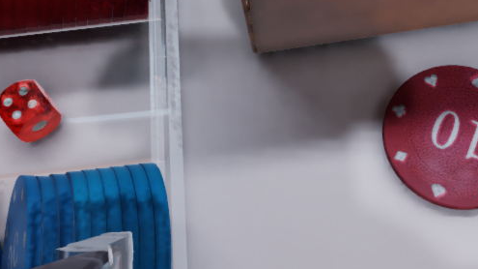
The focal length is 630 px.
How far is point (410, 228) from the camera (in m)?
0.16
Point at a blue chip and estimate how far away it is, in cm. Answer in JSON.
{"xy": [28, 221], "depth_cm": 12.5}
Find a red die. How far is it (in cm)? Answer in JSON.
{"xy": [30, 108], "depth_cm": 16.0}
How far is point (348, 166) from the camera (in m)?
0.16
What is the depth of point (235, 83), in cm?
17.5
